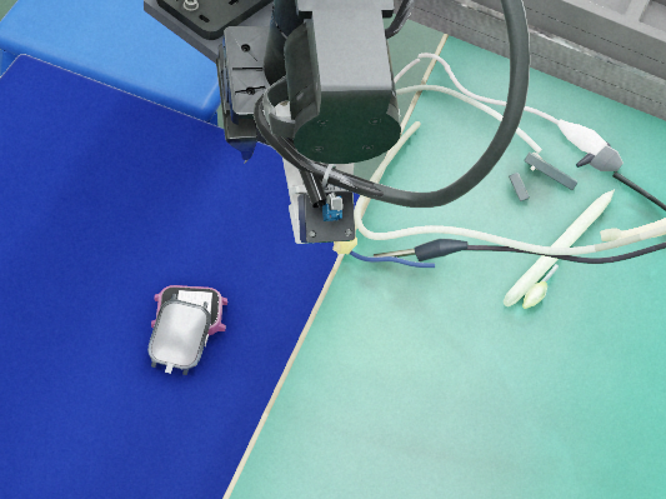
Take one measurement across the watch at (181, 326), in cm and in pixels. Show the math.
Real span: about 5.6 cm
Edge pixels: (170, 372), (188, 301)
Apparent span = sqrt((188 - 170)^2 + (372 - 301)^2) = 73 px
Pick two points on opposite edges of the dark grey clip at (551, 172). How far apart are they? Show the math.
Real span: about 4.7 cm
Edge pixels: (526, 156), (574, 188)
Apparent span = sqrt((574 - 526)^2 + (188 - 156)^2) = 58 px
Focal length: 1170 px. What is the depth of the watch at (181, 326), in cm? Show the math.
Depth = focal length * real span / apparent span = 1170 * 5.6 / 73 = 89.8 cm
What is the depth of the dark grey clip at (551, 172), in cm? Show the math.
Depth = focal length * real span / apparent span = 1170 * 4.7 / 58 = 94.8 cm
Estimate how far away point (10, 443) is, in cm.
86.3
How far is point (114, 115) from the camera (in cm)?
105.5
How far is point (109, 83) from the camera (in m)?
1.354
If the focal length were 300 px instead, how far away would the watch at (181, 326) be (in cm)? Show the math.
Depth = focal length * real span / apparent span = 300 * 5.6 / 73 = 23.0 cm
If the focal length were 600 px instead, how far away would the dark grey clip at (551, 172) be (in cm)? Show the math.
Depth = focal length * real span / apparent span = 600 * 4.7 / 58 = 48.6 cm
